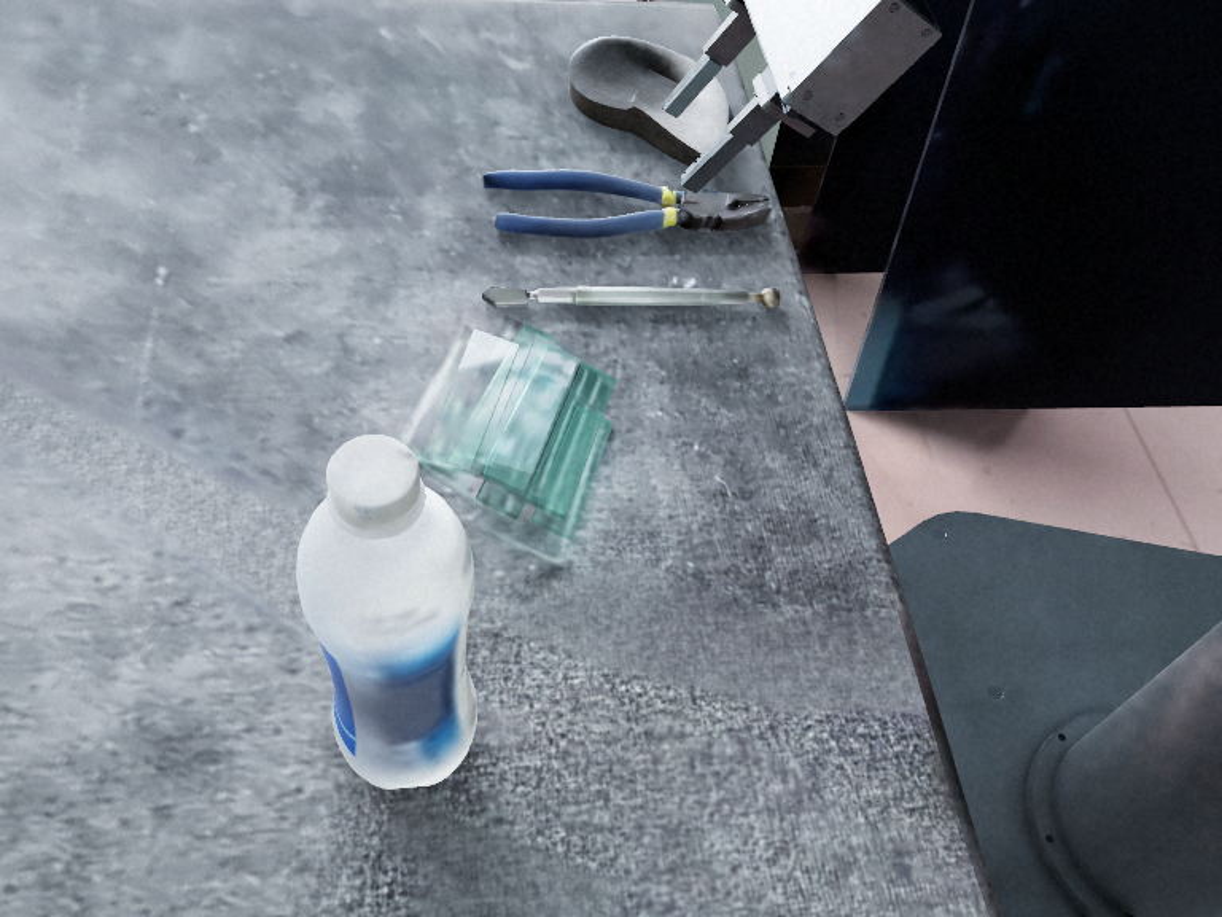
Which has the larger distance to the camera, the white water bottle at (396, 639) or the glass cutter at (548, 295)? glass cutter
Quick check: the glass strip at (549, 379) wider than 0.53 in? Yes.
